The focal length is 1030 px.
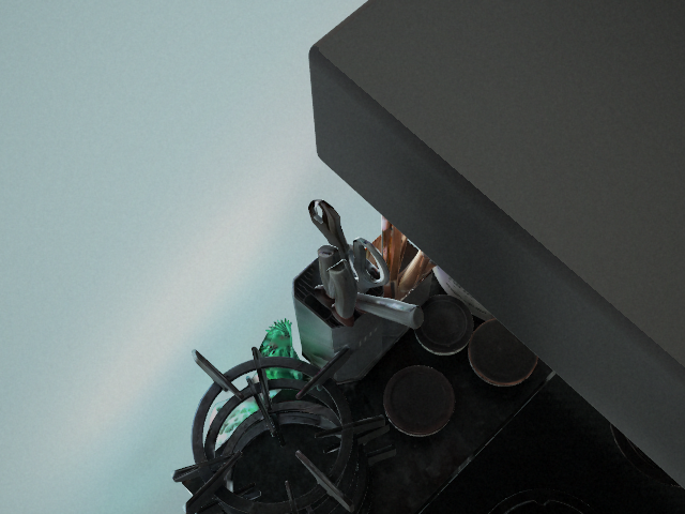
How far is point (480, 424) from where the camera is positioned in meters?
1.168

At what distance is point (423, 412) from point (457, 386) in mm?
70

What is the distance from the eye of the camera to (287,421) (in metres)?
1.156

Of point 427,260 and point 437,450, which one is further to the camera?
point 437,450

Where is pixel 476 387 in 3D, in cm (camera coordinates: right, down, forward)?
(15.5, 15.0, 118.6)

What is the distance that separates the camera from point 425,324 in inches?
46.15

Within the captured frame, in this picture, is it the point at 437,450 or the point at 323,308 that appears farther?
the point at 437,450

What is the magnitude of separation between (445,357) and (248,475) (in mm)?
264

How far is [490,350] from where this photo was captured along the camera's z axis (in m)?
1.164

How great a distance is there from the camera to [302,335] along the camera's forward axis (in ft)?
3.705

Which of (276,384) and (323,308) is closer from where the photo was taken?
(323,308)

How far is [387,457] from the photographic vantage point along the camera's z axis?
1139mm

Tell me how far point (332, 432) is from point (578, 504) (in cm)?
29.5

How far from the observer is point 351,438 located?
1.055m

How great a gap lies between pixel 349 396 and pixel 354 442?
0.356ft

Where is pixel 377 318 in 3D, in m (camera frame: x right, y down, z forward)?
(0.036, 0.064, 1.074)

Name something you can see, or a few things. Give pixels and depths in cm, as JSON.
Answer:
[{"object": "dark grey utensil", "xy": [335, 239], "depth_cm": 96.2}, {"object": "dark round disc", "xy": [421, 408], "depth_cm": 113.9}, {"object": "black circular rack", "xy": [218, 485], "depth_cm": 103.2}, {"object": "small round black disc", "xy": [454, 334], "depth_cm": 116.7}]

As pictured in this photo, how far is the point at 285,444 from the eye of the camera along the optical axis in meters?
1.116
